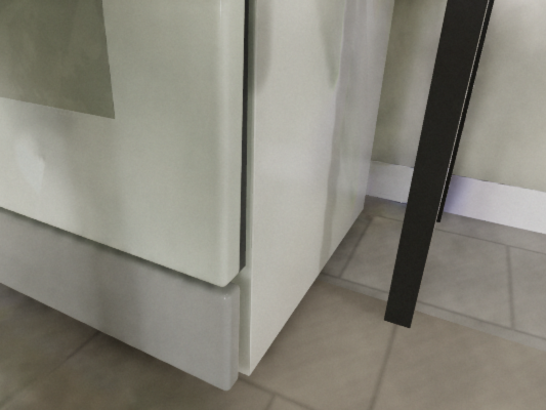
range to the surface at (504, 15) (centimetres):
91.7
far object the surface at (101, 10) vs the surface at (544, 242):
surface at (544, 242)
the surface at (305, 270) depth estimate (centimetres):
73.4
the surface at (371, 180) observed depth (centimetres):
118.6
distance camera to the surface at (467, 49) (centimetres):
53.3
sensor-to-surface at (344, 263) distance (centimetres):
89.9
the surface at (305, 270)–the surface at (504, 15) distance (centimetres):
69.9
